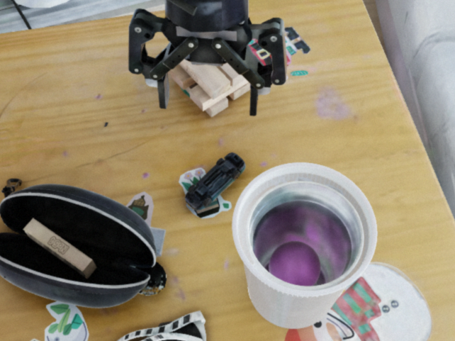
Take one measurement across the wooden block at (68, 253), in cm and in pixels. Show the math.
Real size ~ 7.9 cm
Edge pixels: (27, 224), (93, 271)
Size in the image = sqrt((93 - 27)**2 + (271 - 224)**2) = 81 px
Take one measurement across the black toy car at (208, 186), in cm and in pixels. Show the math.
Real size ~ 7.6 cm
Edge pixels: (189, 206), (240, 156)
Size in the image = sqrt((240 - 189)**2 + (206 - 156)**2) = 71 px
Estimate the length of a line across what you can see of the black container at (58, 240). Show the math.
Real size ~ 14.0 cm
Edge pixels: (3, 222), (133, 266)
Size in the image = sqrt((133 - 3)**2 + (266 - 222)**2) = 137 px
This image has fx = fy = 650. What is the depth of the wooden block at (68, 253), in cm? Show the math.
Depth = focal length * real size / size in the image = 650 * 7.9 / 81 = 63.4 cm
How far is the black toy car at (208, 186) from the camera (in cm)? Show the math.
Depth = focal length * real size / size in the image = 650 * 7.6 / 71 = 69.6 cm
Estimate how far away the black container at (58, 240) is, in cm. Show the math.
Depth = focal length * real size / size in the image = 650 * 14.0 / 137 = 66.4 cm
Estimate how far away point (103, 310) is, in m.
0.629
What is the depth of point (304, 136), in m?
0.738
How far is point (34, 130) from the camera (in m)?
0.737
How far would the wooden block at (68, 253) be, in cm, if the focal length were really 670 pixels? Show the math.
Depth = focal length * real size / size in the image = 670 * 7.9 / 81 = 65.3 cm
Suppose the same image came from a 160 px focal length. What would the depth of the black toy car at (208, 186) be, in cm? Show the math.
Depth = focal length * real size / size in the image = 160 * 7.6 / 71 = 17.1 cm
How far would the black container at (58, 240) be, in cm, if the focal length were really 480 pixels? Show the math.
Depth = focal length * real size / size in the image = 480 * 14.0 / 137 = 49.1 cm
